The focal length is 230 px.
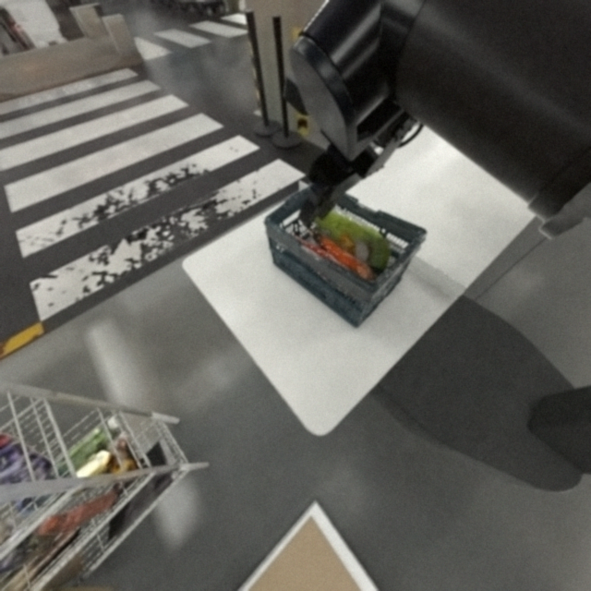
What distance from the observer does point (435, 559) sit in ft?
2.833

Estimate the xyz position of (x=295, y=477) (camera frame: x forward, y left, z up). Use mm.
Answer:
(1010, 2, -785)

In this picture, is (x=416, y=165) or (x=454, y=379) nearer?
(x=454, y=379)

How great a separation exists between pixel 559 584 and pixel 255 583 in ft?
3.463

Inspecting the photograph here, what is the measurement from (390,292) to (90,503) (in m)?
0.991

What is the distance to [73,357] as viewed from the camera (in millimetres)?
1353

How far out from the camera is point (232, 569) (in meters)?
0.875

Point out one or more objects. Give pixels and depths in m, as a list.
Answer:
- dark blue-grey crate [327,295]: 0.558 m
- wire rack [18,389]: 0.534 m
- brown panel [325,526]: 0.876 m

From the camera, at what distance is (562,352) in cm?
123.4

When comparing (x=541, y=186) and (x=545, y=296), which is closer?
(x=541, y=186)

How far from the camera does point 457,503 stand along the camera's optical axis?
37.04 inches

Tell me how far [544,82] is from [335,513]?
128.4 cm

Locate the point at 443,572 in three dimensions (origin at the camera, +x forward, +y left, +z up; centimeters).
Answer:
(84.6, -53.4, -99.6)

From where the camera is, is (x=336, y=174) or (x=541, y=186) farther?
(x=336, y=174)

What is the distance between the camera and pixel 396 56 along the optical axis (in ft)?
0.507

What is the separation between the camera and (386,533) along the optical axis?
90.6 centimetres

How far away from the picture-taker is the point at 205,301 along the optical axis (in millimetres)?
1513

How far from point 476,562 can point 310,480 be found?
0.636 metres
